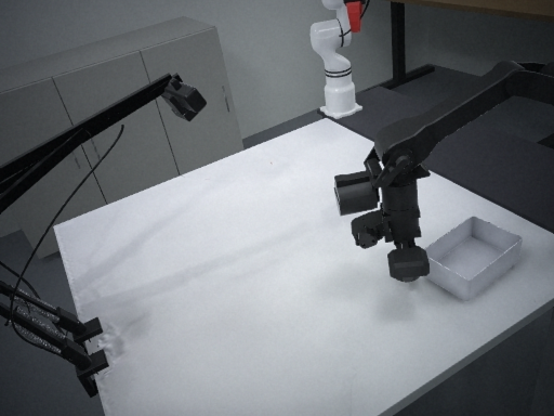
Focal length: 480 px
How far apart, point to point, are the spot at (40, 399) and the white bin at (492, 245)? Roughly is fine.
162 cm
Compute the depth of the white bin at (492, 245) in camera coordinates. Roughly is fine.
93 cm
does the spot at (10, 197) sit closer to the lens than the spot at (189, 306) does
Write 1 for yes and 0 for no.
1
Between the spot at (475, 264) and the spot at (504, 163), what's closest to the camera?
the spot at (475, 264)
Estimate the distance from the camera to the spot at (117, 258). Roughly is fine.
111 cm
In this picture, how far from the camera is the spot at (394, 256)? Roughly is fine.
77 cm
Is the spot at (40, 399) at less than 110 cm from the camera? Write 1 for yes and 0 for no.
0
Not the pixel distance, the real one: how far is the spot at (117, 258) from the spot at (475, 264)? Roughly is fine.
76 cm
